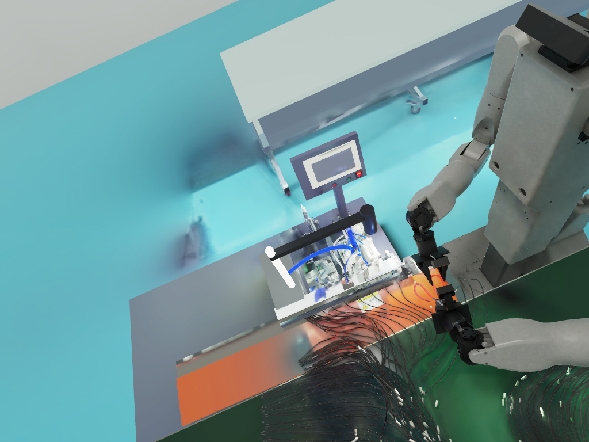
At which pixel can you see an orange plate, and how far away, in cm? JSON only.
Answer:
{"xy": [266, 363], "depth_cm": 122.5}

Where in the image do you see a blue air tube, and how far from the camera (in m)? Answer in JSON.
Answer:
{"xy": [302, 261], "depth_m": 1.234}

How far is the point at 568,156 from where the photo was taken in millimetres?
905

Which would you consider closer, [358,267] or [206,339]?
[358,267]

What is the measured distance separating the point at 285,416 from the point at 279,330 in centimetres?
27.4

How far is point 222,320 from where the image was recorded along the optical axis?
1.50 meters

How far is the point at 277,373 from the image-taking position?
119.8cm

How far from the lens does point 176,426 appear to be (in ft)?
4.32

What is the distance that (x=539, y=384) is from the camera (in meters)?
0.98

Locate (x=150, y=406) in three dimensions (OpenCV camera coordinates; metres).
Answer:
(-0.548, 0.708, 1.379)

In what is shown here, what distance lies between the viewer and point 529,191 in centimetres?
101.2

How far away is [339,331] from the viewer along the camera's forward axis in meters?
1.21

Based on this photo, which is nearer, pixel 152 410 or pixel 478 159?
pixel 478 159

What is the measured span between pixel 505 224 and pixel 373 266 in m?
0.53

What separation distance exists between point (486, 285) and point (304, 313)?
996mm

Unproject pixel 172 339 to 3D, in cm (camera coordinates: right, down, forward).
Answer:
(-51.0, 49.6, 150.8)

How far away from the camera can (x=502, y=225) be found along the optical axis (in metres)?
1.35

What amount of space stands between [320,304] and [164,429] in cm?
73.1

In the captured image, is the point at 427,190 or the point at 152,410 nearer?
the point at 427,190
